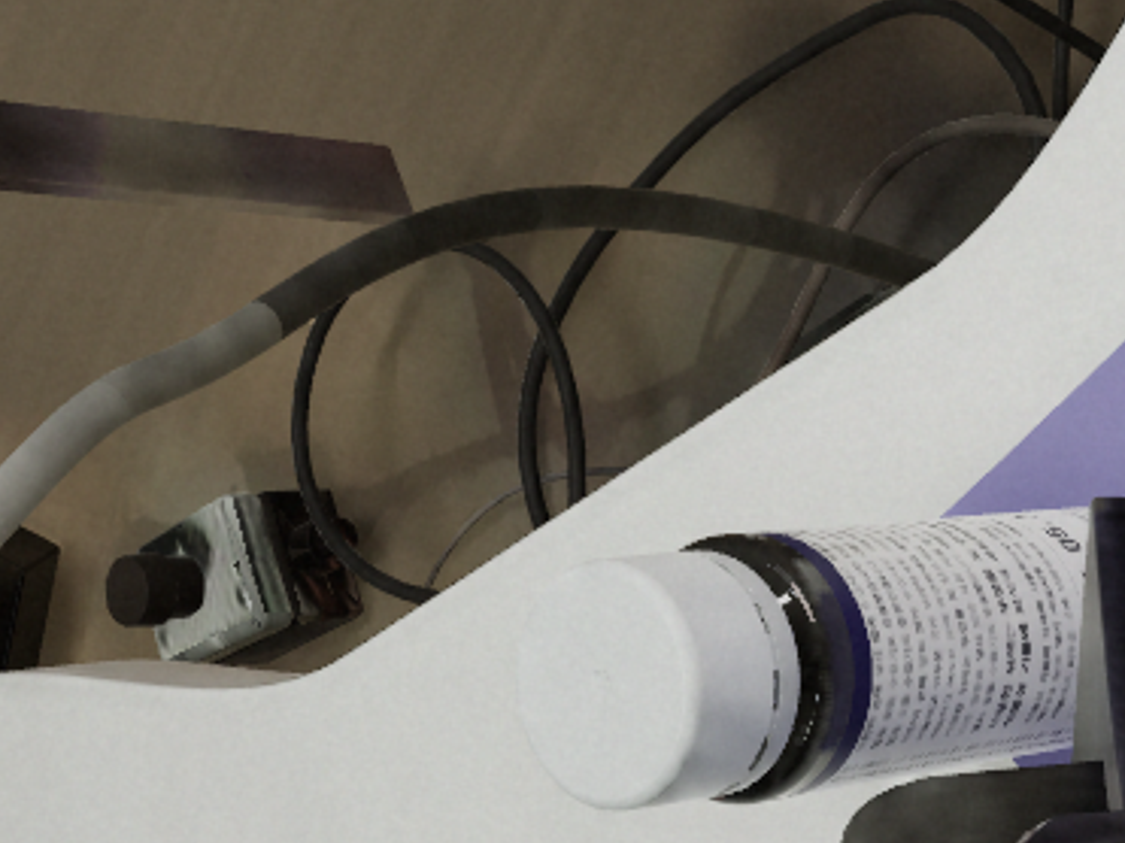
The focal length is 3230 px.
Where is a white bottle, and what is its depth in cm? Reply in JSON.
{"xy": [862, 647], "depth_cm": 28.1}
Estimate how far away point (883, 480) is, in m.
0.354
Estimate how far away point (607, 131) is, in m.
1.385
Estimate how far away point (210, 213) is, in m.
1.543
